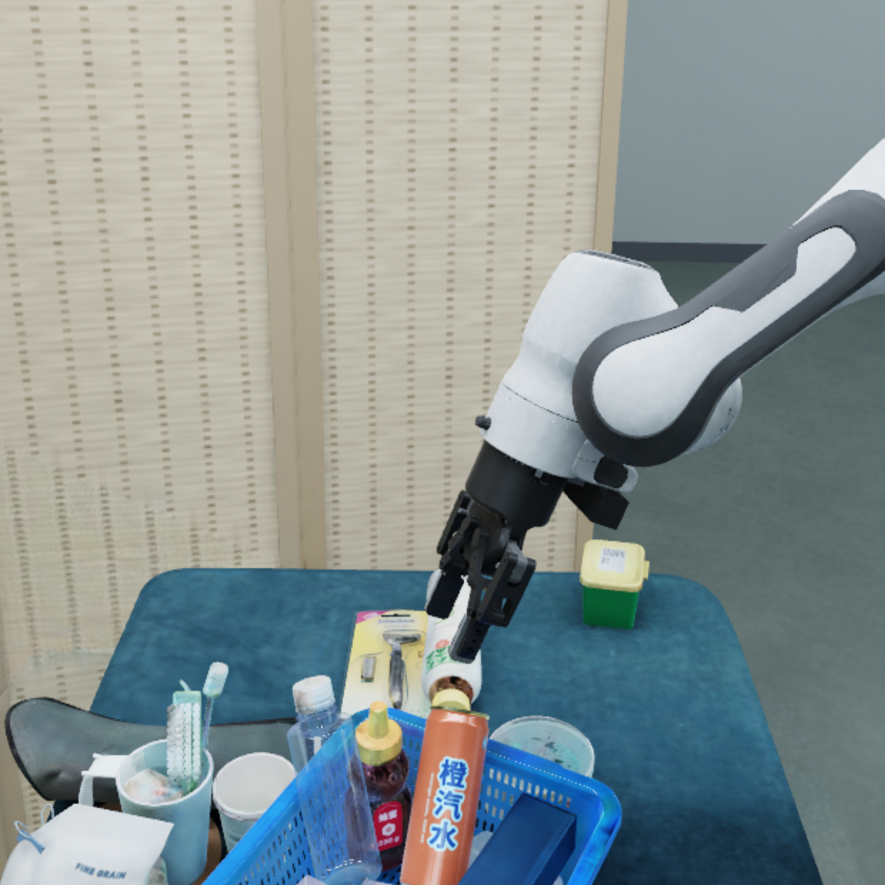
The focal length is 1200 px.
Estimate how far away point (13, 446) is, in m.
1.746
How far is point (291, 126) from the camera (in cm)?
167.4
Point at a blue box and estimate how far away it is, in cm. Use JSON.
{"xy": [534, 854], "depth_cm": 98.6}
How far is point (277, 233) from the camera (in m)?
1.723
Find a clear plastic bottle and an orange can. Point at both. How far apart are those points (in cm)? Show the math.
Clear plastic bottle: pixel (320, 792), depth ~ 99.9 cm
Orange can: pixel (447, 735), depth ~ 103.3 cm
Gap across the image ~ 11.0 cm
Depth gap = 103.3 - 99.9 = 3.4 cm
Straight-line distance = sqrt(gap across the image**2 + depth gap**2) = sqrt(11.0**2 + 3.4**2) = 11.5 cm
